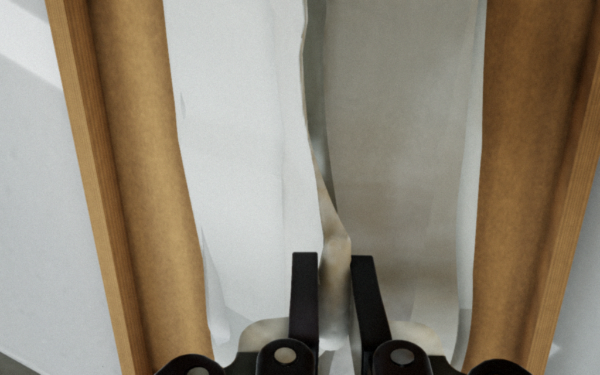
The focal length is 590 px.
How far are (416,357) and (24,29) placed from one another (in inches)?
9.00

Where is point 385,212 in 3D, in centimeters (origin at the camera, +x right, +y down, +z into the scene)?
(3.6, 1.1, 24.8)

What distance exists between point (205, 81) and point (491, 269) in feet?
0.486

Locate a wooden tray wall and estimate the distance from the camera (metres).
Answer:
[580,147], 0.211 metres

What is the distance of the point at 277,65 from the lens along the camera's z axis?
7.53 inches

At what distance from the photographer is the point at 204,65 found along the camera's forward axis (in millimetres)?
226

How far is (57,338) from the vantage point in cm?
35.5

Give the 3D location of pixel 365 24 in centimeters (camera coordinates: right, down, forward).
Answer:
(2.4, -6.0, 21.5)

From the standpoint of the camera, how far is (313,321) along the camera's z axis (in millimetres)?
137

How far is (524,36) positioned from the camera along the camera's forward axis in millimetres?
213

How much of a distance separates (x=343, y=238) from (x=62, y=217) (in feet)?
0.656

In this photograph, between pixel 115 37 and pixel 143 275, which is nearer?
pixel 115 37

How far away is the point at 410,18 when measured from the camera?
0.211 meters

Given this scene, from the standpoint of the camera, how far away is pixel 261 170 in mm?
226

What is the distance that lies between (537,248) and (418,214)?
0.179 ft

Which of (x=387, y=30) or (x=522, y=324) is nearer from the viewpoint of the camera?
(x=387, y=30)

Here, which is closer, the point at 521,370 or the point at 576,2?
the point at 521,370

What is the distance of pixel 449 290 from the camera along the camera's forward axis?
0.839ft
